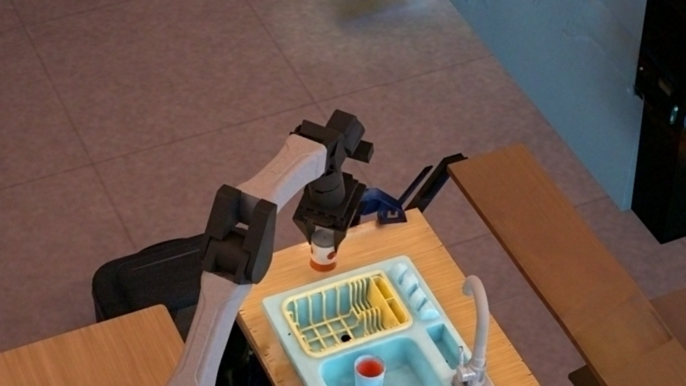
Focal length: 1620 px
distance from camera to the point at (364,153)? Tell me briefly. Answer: Estimated at 2.66 m.
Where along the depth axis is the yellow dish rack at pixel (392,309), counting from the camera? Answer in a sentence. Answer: I'd estimate 2.64 m.
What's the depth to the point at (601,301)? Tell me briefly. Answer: Close to 2.65 m.
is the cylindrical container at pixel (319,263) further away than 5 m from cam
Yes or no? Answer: No
